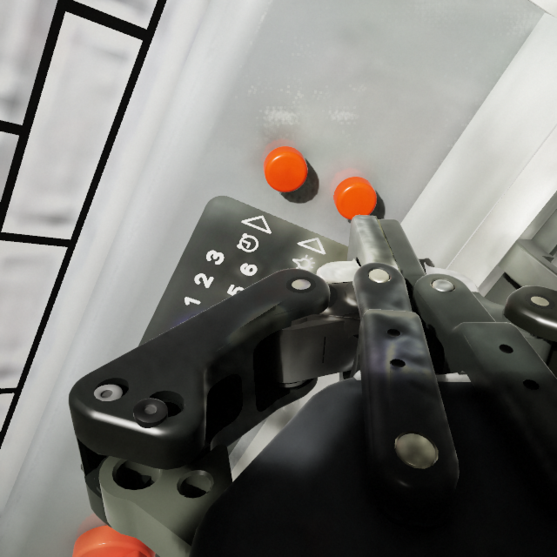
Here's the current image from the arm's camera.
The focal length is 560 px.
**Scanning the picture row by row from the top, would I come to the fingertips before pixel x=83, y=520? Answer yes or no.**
Yes

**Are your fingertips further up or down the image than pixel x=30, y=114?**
Down

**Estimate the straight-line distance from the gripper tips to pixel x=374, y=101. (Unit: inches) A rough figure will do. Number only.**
2

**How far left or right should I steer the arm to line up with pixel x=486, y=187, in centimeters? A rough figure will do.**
right 4

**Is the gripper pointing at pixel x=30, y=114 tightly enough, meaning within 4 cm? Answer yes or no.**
No

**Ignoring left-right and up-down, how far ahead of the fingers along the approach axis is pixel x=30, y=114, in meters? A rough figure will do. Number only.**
0.02

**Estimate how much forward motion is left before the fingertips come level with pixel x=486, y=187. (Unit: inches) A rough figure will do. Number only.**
1

